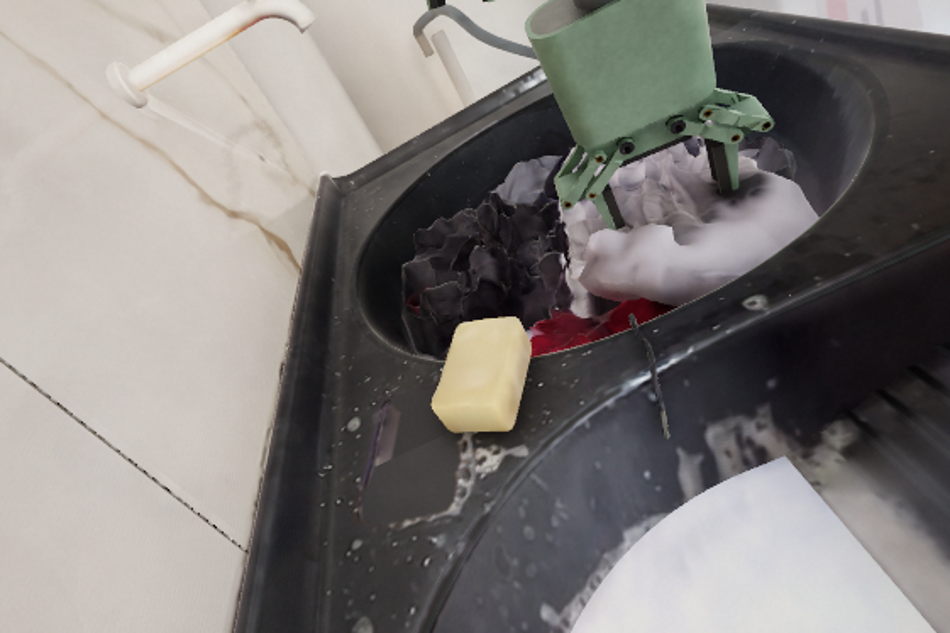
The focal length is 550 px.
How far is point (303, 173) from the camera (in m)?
0.752
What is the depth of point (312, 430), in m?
0.393
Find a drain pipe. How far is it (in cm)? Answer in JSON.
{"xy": [454, 66], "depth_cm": 144.9}
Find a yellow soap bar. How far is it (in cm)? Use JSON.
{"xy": [469, 386], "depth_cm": 32.3}
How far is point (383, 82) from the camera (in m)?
1.545
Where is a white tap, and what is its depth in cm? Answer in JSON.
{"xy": [243, 16], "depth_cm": 40.3}
